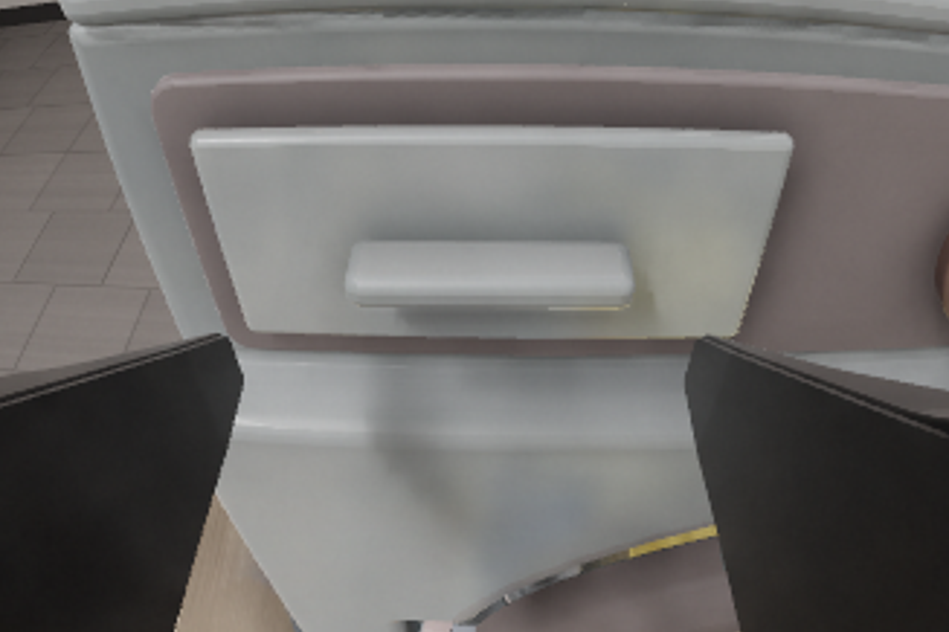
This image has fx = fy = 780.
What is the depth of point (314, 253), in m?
0.139
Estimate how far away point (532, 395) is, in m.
0.167
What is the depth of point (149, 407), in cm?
8.8
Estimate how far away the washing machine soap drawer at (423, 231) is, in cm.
13.9
